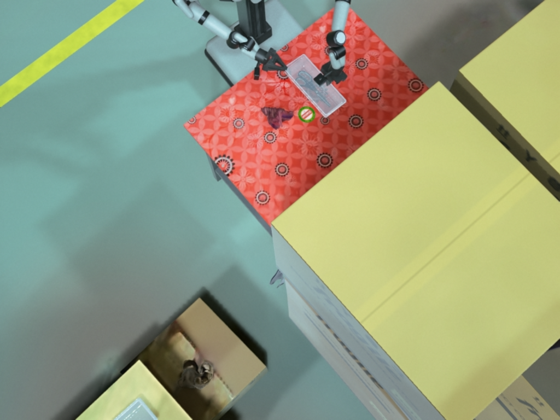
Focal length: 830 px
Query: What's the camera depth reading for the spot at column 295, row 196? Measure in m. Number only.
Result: 3.51
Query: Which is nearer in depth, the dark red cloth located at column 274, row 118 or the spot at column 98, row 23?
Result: dark red cloth located at column 274, row 118
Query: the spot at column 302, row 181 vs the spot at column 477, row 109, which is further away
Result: spot at column 302, row 181
